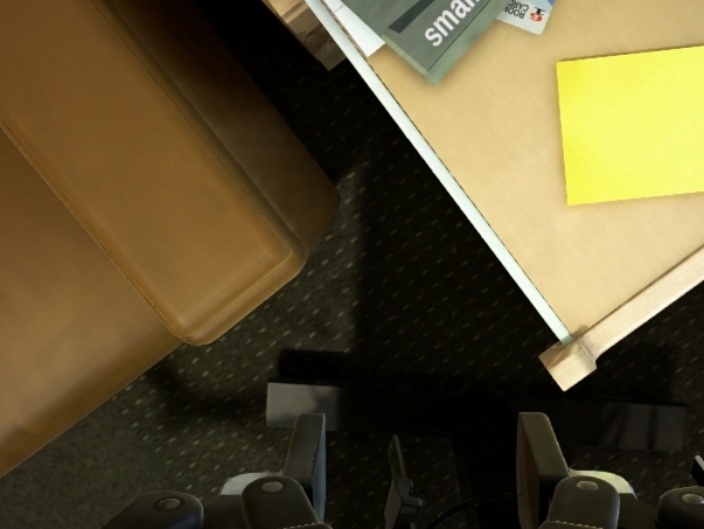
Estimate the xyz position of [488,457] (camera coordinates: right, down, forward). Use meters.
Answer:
(0.159, 0.224, 1.010)

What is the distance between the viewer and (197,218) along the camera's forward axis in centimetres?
58.1

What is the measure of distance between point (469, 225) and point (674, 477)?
502 mm

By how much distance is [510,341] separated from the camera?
51.12 inches

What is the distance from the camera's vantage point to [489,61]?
1.838 feet

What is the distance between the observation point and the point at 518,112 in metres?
0.565

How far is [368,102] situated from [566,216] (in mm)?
719

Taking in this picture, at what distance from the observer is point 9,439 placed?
0.880m

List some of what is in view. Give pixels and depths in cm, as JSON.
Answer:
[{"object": "yellow packet", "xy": [671, 136], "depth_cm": 56.1}]

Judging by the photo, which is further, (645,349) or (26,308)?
(645,349)

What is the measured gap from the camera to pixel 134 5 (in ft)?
2.192

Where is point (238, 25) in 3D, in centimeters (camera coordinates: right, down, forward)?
(-16.0, -33.8, 124.6)

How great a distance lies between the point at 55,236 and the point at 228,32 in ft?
1.705

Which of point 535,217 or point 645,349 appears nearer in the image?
point 535,217

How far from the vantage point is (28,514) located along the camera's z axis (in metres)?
1.382

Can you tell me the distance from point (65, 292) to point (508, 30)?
19.84 inches

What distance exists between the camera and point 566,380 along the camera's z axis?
1.873 ft
